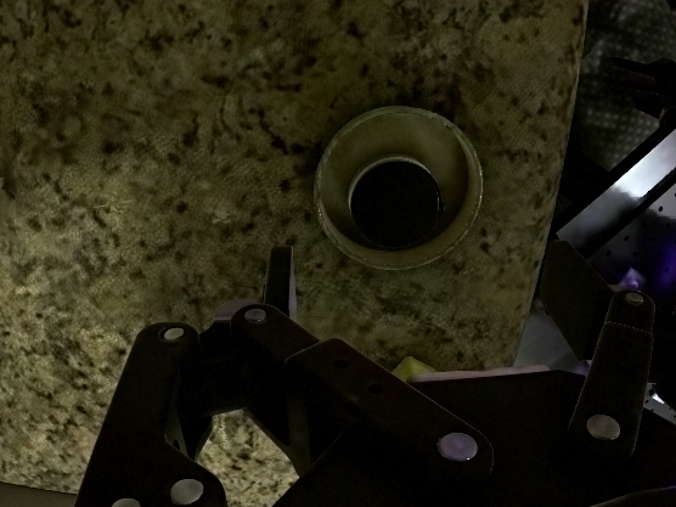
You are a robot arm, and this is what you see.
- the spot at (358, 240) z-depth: 25.1 centimetres
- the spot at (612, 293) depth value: 12.9 centimetres
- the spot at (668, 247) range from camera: 51.7 centimetres
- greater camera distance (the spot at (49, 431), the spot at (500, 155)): the spot at (49, 431)
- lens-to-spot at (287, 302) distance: 12.7 centimetres
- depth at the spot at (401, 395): 8.5 centimetres
